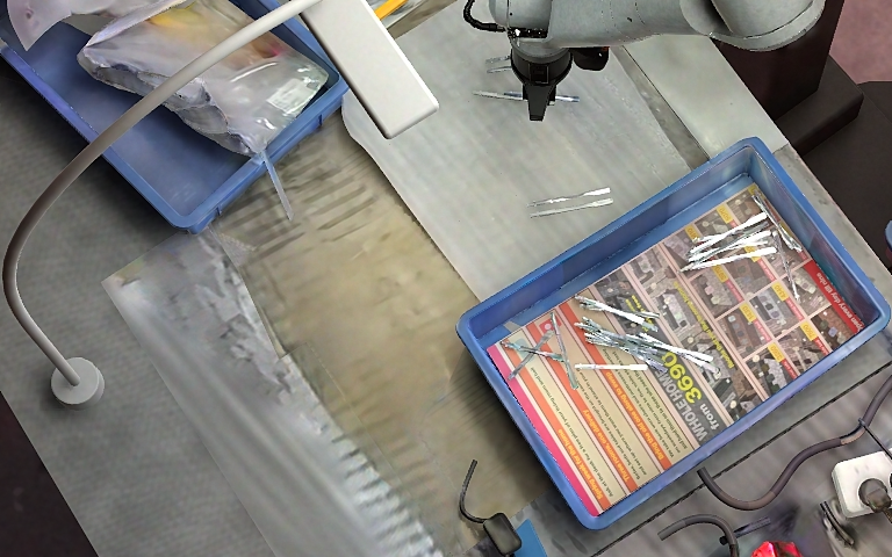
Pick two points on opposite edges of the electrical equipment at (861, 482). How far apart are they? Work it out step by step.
Actual size ≈ 6.7 cm
Opposite edges: (861, 456), (861, 514)
Apparent size = 514 - 456 = 58 px
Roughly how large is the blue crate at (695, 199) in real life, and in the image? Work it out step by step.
Actual size ≈ 43.6 cm
Opposite edges: (520, 430), (830, 230)
Apparent size = sqrt((830 - 520)^2 + (430 - 230)^2) = 369 px
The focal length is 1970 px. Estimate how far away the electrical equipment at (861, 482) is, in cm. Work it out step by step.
Distance = focal length * actual size / apparent size = 1970 * 6.7 / 58 = 227.6 cm
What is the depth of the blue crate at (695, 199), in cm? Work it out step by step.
Distance = focal length * actual size / apparent size = 1970 * 43.6 / 369 = 232.8 cm
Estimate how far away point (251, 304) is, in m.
2.401
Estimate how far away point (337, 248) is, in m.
2.420
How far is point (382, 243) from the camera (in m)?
2.420
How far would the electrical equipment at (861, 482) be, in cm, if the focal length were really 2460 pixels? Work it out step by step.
Distance = focal length * actual size / apparent size = 2460 * 6.7 / 58 = 284.2 cm
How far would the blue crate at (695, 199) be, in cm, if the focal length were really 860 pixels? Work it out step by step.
Distance = focal length * actual size / apparent size = 860 * 43.6 / 369 = 101.6 cm
